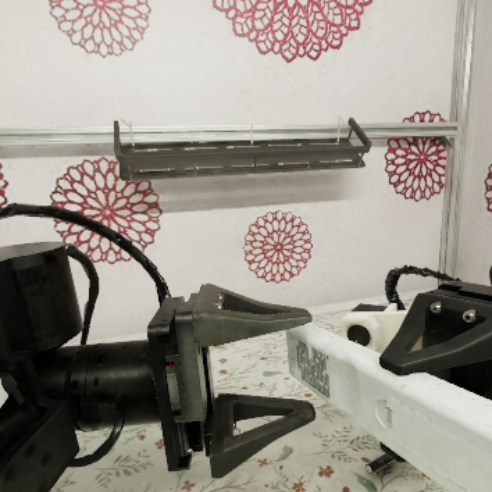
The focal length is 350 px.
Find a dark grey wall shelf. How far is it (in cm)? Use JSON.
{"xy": [218, 154], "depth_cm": 60.1}
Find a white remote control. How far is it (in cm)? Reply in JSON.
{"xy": [350, 373], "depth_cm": 21.4}
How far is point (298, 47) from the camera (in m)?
0.717
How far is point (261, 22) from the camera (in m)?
0.687
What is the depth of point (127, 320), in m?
0.755
